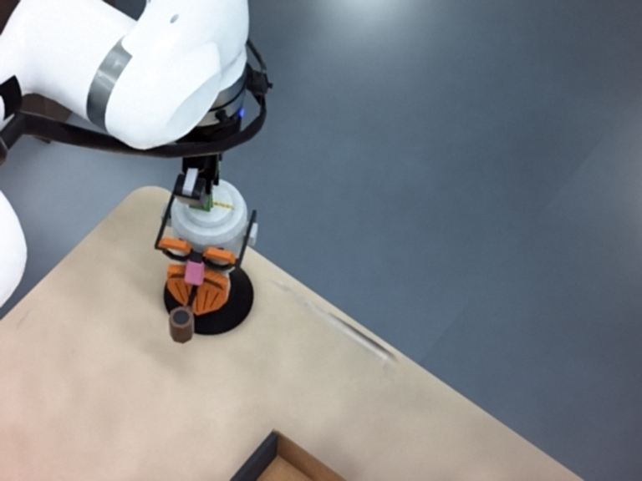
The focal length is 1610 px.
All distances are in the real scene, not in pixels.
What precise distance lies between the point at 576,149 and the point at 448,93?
0.894 ft

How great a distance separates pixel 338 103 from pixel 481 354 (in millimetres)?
595

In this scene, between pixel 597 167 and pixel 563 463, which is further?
pixel 597 167

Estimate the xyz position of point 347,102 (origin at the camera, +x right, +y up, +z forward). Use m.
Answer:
(0.051, 0.269, 3.136)

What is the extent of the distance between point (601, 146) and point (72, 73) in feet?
6.26

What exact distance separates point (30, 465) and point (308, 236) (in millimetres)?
1294

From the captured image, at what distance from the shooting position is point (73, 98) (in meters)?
1.38

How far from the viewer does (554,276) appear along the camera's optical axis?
2.96 metres

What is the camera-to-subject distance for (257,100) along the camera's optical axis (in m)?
1.59

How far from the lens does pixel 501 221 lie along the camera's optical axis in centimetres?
301.4

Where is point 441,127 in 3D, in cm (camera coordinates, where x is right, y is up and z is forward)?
(23.4, 21.9, 311.8)

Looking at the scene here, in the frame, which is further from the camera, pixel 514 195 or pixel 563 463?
pixel 514 195

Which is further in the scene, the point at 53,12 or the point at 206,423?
the point at 206,423

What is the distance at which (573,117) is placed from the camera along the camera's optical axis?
10.336 feet

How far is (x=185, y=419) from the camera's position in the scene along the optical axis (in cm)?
177.4

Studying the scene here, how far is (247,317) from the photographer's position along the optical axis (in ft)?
6.05

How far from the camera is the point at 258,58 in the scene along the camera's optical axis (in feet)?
4.94
